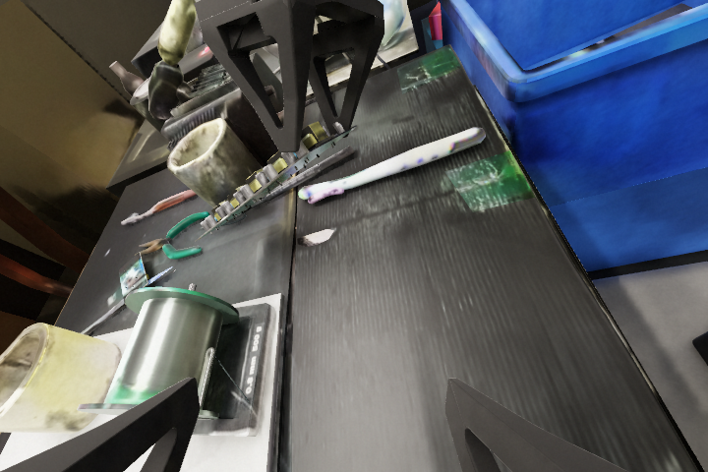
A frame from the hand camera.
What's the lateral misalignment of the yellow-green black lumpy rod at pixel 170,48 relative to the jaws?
Looks like 0.188 m left.
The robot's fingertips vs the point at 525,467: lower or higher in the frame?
In the frame, the robot's fingertips appear higher than the point at 525,467.
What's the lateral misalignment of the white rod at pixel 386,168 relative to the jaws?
Looks like 0.064 m right.
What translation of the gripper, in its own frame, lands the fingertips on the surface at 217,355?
In the tool frame, the offset from the fingertips to the surface at 217,355 is 0.101 m left, 0.098 m down and 0.153 m forward.
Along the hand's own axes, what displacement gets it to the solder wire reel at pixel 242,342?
Shift 0.077 m left, 0.084 m down and 0.153 m forward.
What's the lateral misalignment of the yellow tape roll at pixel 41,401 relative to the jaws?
Looks like 0.256 m left.
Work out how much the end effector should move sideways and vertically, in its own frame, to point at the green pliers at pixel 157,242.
To center the green pliers at pixel 157,242 on the tool axis, the gripper moves 0.250 m left and 0.042 m down.
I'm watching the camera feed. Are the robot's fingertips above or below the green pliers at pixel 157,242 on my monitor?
In the picture, the robot's fingertips are below the green pliers at pixel 157,242.
